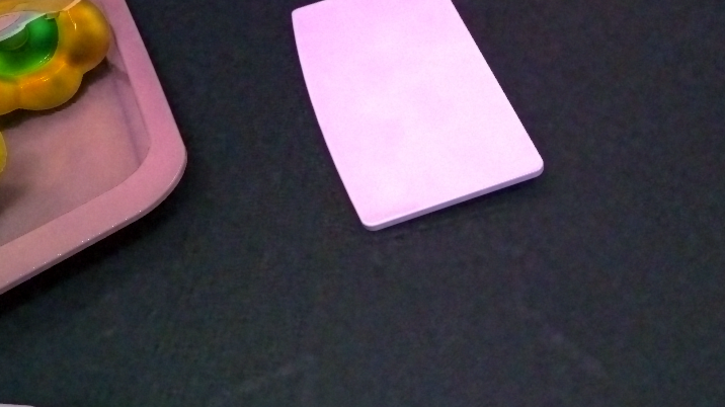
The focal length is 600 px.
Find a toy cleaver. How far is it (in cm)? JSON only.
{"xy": [435, 139], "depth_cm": 15.5}
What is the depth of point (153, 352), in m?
0.123
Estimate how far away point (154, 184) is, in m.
0.139
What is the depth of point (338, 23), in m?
0.200
